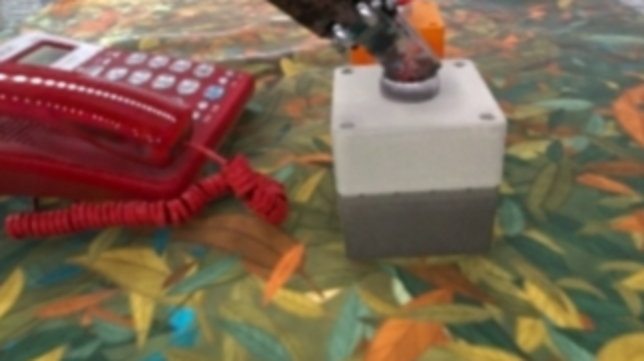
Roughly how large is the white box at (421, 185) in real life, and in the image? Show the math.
Physical size ≈ 8.7 cm
Edges: (416, 84), (425, 256)
Apparent size = sqrt((425 - 416)^2 + (256 - 84)^2) = 172 px
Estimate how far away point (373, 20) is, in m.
0.191
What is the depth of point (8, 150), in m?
0.282
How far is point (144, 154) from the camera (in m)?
0.271
